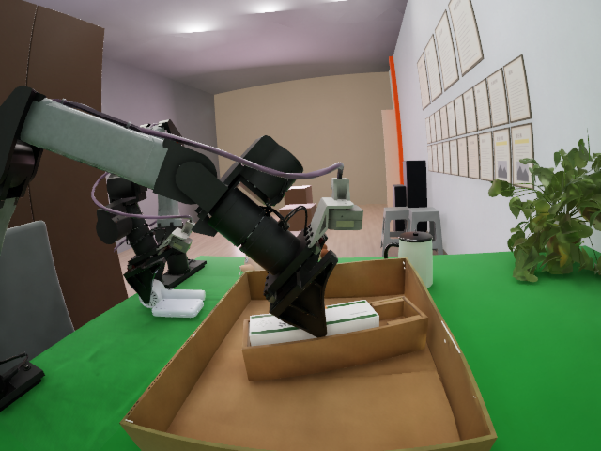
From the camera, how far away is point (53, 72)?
93.8cm

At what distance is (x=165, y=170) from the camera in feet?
0.95

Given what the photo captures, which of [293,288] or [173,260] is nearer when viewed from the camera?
[293,288]

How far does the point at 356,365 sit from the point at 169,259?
61.3cm

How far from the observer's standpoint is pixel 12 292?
635 millimetres

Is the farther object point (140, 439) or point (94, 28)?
point (94, 28)

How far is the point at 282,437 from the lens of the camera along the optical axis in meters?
0.27

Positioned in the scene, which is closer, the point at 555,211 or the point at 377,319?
the point at 377,319

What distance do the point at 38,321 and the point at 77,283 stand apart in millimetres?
468

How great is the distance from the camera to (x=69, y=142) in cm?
24.6

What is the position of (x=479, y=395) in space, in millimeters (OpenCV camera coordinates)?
(161, 153, 205)

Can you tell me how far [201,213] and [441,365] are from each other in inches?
13.74

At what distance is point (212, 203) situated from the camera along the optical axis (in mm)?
309

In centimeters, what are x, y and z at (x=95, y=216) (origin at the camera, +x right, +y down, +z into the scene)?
(-106.7, -4.6, 130.0)

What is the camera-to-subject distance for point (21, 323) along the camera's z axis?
0.65m

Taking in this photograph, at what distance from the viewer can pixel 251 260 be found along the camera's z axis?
2.375 feet

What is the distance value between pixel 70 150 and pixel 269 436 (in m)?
0.38
